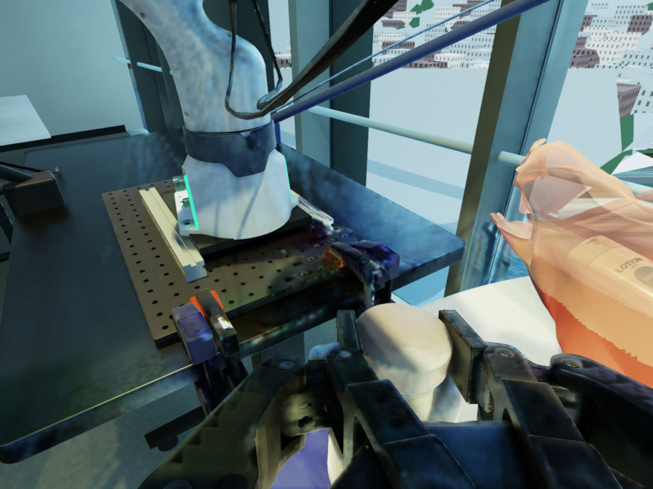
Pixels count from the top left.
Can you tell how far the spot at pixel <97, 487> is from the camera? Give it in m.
about 1.199 m
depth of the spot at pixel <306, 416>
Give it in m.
about 0.112 m
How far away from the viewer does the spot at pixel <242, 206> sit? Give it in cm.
about 49.6 cm
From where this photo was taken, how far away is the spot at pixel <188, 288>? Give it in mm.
about 470 mm
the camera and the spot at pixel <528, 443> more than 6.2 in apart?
no
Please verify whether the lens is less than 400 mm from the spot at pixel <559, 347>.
yes
